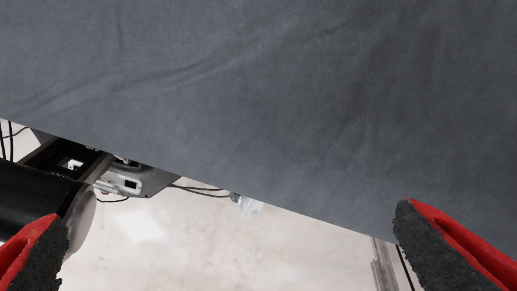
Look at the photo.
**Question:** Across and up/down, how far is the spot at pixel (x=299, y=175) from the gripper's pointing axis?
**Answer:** 62 mm right / 69 mm down

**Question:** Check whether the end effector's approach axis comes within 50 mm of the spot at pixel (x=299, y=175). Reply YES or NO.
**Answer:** NO

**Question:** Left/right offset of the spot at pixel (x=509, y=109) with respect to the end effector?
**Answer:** 172 mm right

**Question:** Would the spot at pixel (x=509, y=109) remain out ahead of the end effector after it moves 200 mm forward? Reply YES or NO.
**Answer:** NO

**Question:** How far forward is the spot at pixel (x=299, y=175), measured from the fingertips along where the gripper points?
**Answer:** ~142 mm

